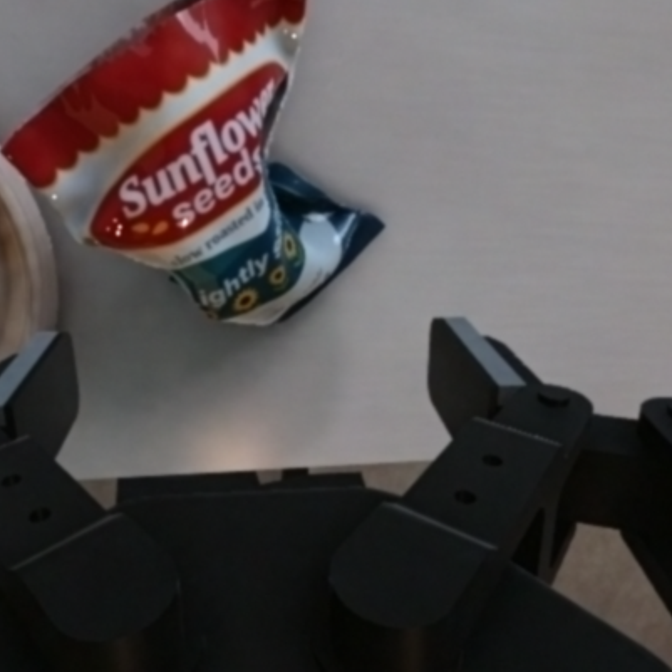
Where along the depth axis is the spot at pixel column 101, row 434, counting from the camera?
342mm.
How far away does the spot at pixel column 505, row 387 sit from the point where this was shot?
116mm.
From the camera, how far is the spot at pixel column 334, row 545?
77mm.
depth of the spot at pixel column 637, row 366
444mm.
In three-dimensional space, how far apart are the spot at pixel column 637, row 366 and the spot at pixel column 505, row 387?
369mm.
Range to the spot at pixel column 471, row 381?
125mm.
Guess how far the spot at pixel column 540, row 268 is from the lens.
396mm.
